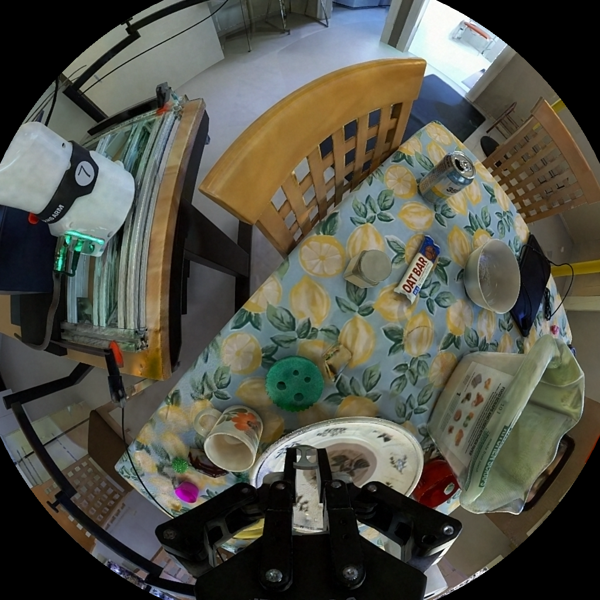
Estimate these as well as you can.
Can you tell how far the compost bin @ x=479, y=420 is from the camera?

About 9.4 in.

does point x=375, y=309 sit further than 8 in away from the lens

Yes

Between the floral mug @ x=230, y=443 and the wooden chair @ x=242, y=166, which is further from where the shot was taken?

Probably the floral mug.

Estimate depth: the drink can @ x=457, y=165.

The camera is 10.7 in from the drink can @ x=457, y=165.

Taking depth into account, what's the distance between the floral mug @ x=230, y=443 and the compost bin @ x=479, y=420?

roughly 17.0 in

